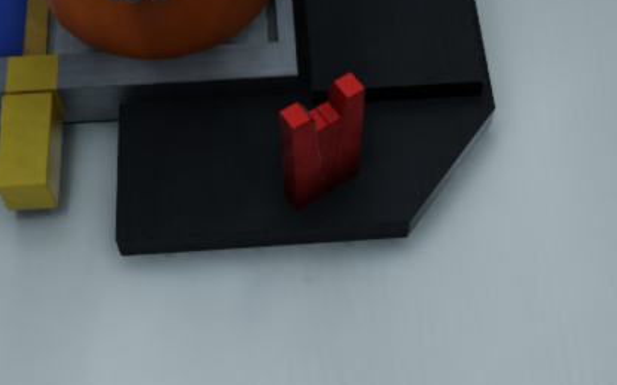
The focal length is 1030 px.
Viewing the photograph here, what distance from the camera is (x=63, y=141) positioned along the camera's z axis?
347 mm

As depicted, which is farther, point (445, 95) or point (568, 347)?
point (445, 95)

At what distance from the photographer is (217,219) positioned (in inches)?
12.52

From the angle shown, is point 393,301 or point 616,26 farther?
point 616,26

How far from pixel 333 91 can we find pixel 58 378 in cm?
11.7

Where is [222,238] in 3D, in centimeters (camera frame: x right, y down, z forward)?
(-2.6, 1.4, 31.8)

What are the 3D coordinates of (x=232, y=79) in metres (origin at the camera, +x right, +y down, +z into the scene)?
(-0.024, -0.036, 0.331)

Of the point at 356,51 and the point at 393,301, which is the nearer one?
the point at 393,301

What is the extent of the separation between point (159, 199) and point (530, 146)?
124 millimetres

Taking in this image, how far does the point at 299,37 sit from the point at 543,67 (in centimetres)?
8.6

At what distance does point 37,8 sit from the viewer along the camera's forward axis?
352mm

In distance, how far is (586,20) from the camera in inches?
14.57

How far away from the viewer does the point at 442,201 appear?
0.334 metres

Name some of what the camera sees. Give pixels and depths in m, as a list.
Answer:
- yellow bar (21, 164): 0.316 m

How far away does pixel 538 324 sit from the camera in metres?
0.313

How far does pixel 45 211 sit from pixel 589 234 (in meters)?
0.175

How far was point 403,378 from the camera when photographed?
30.6cm

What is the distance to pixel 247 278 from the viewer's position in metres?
0.322
